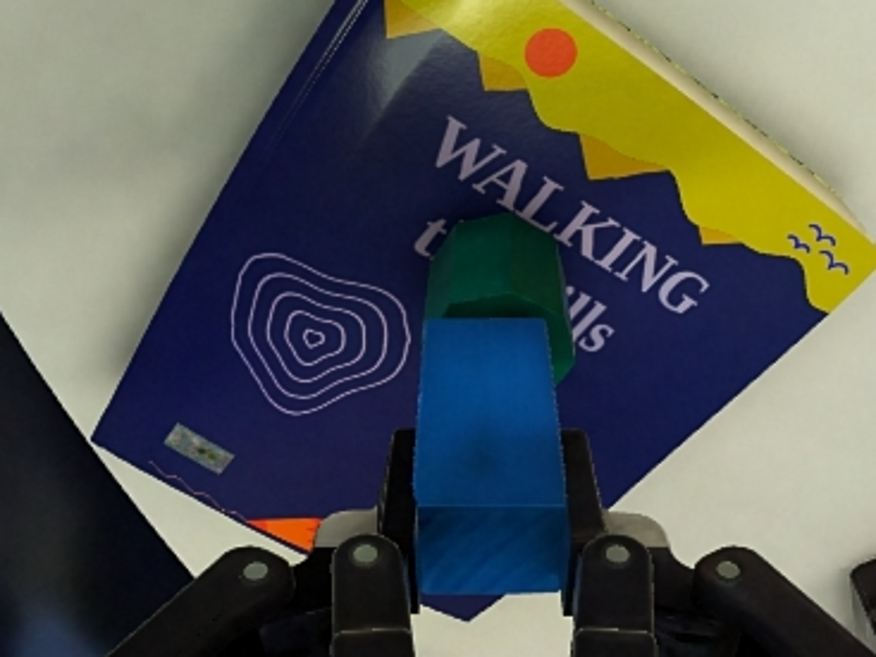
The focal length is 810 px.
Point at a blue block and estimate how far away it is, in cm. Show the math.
Pixel: (516, 486)
Endpoints: (415, 456), (563, 456)
Size in the image = 563 − 415 = 148 px
Real size ≈ 2.9 cm
Depth = focal length × real size / size in the image = 810 × 2.9 / 148 = 15.9 cm
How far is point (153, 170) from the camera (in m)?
0.278
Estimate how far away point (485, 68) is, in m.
0.214
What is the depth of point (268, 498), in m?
0.300
